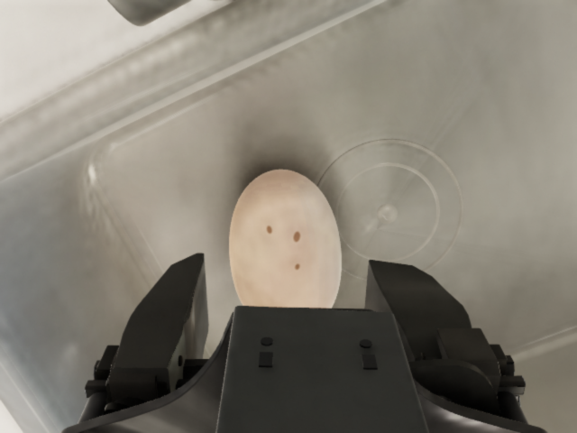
The surface at [96, 73] lies at roughly 15.6 cm from the camera.
Between the surface at [452, 430] and the surface at [88, 331], the nearer to the camera turns out to be the surface at [452, 430].
Depth comparison of the surface at [335, 153] and the surface at [246, 337]: the farther is the surface at [335, 153].
